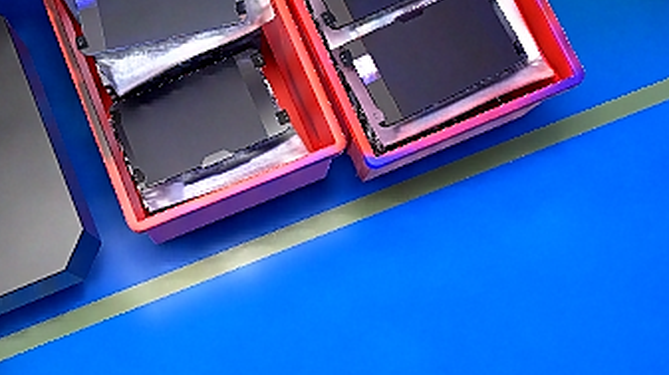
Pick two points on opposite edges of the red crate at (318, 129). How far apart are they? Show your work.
Actual size: about 43.8 cm
Edges: (83, 105), (293, 22)
Apparent size = sqrt((293 - 83)^2 + (105 - 22)^2) = 226 px
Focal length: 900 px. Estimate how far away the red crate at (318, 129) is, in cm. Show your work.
Distance from the camera = focal length * actual size / apparent size = 900 * 43.8 / 226 = 174.4 cm
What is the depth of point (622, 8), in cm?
208.3
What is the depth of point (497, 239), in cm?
197.6
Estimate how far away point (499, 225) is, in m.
1.982
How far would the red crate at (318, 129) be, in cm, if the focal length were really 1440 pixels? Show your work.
Distance from the camera = focal length * actual size / apparent size = 1440 * 43.8 / 226 = 279.1 cm
